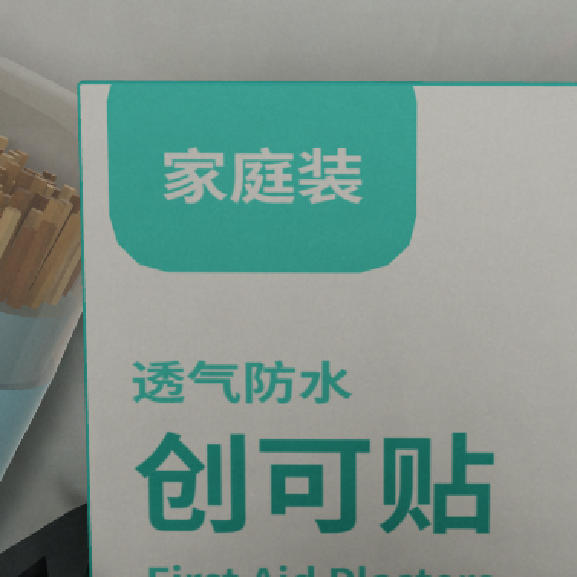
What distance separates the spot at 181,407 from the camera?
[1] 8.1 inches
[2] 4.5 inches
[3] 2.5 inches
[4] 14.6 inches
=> [2] 4.5 inches
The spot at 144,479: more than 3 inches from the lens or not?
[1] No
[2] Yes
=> [2] Yes
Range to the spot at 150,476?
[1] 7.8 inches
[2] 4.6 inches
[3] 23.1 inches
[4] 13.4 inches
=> [2] 4.6 inches
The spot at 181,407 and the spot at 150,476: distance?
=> 0.3 inches
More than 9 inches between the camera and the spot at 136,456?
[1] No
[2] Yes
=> [1] No
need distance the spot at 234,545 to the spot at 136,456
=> 0.5 inches
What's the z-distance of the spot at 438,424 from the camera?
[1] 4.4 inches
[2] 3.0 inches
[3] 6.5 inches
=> [1] 4.4 inches
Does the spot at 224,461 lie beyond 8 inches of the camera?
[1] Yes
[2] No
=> [2] No
